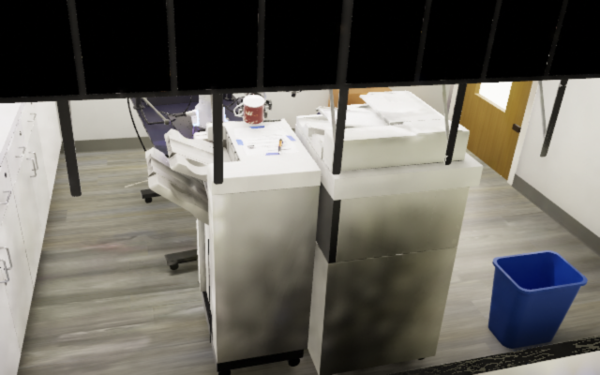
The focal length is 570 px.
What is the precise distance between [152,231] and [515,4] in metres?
2.480

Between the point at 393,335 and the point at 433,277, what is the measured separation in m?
0.319

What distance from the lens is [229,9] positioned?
154.9 cm

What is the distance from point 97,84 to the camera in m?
1.547

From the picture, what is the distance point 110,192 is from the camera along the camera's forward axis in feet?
12.776

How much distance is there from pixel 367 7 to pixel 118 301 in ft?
6.613

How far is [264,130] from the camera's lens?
7.946 feet

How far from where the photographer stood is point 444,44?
1.778 m

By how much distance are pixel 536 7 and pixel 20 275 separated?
7.675ft

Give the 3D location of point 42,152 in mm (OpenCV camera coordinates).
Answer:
(-1543, -211, 3435)

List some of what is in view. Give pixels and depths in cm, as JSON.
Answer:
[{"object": "white paper sheet", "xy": [253, 141], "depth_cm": 232.0}, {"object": "red mug", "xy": [249, 117], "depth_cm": 240.2}, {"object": "waste bin", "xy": [547, 293], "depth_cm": 260.6}, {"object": "cabinet door", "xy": [33, 253], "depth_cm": 288.9}, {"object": "drawer", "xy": [13, 150], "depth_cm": 264.6}]

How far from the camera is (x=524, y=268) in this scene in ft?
9.319

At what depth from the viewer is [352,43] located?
66.62 inches

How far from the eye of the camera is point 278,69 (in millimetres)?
1668

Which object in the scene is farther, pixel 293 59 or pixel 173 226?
pixel 173 226

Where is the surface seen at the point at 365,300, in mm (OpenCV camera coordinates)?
(264, 458, 2323)

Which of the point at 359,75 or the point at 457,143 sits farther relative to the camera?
the point at 457,143

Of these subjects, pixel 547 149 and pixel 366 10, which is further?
pixel 547 149
